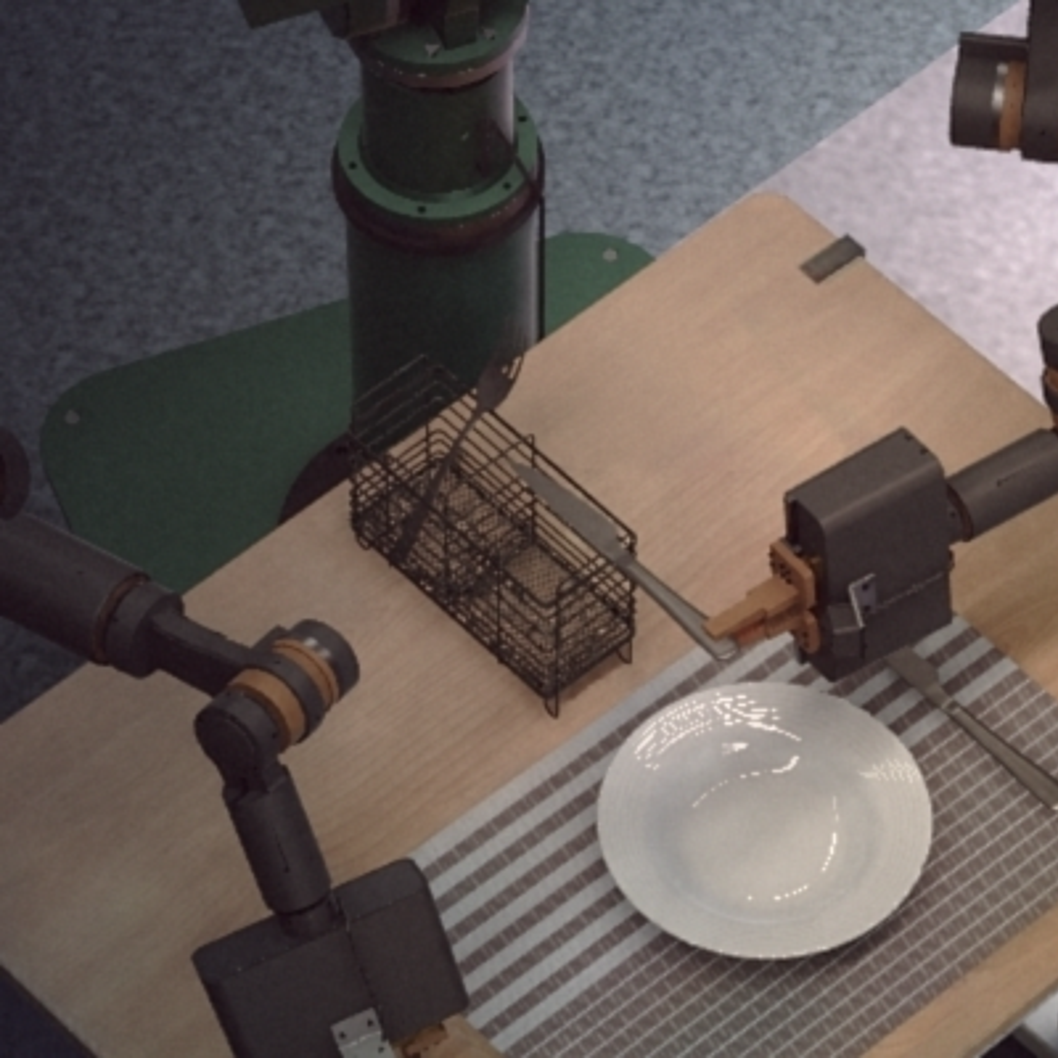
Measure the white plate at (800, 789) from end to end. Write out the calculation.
Actual size ~ 20.9 cm
Endpoints: (597, 819), (930, 819)
Size in pixels = 930 - 597 = 333 px
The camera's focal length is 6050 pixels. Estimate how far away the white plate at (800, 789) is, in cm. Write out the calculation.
Distance = focal length * actual size / size in pixels = 6050 * 20.9 / 333 = 379.7 cm
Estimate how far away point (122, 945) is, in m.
3.78
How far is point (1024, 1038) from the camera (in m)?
4.48
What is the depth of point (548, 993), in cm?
376.5
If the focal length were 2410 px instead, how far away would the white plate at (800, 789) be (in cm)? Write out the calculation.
Distance = focal length * actual size / size in pixels = 2410 * 20.9 / 333 = 151.3 cm
